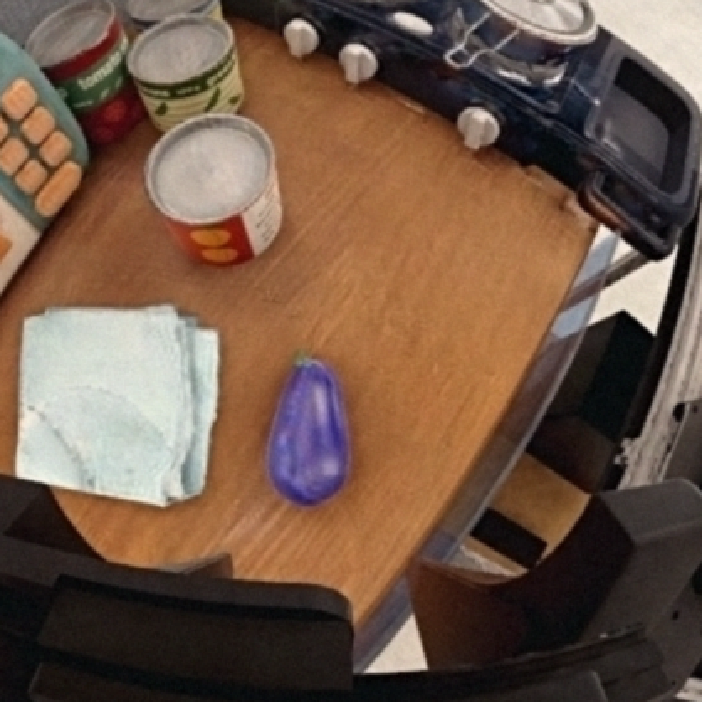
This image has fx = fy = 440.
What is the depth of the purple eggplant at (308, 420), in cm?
20.8
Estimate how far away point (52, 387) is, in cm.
21.7
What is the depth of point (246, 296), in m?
0.242
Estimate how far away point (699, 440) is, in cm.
21.6
